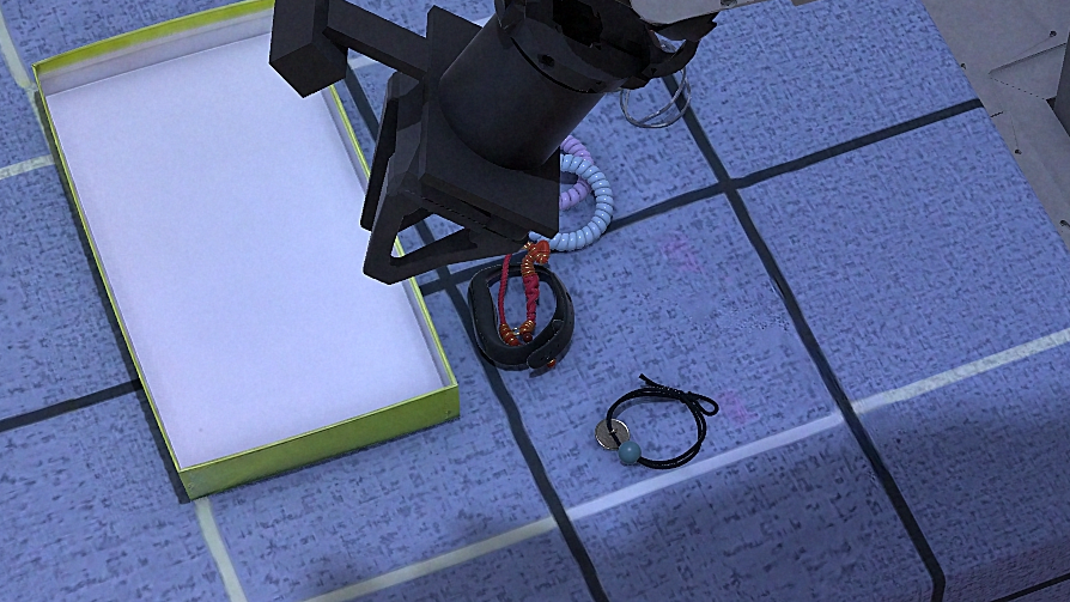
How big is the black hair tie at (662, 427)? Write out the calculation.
True size ~ 5.2 cm
Edges: (612, 404), (700, 446)
Size in pixels = sqrt((700 - 612)**2 + (446 - 404)**2) = 98 px
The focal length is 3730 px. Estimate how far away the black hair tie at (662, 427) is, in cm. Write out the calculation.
Depth = focal length * true size / size in pixels = 3730 * 5.2 / 98 = 197.9 cm
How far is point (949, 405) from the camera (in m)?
1.994
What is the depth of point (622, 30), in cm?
155.6
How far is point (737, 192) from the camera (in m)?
2.072
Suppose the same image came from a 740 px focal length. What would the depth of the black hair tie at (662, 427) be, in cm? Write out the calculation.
Depth = focal length * true size / size in pixels = 740 * 5.2 / 98 = 39.3 cm
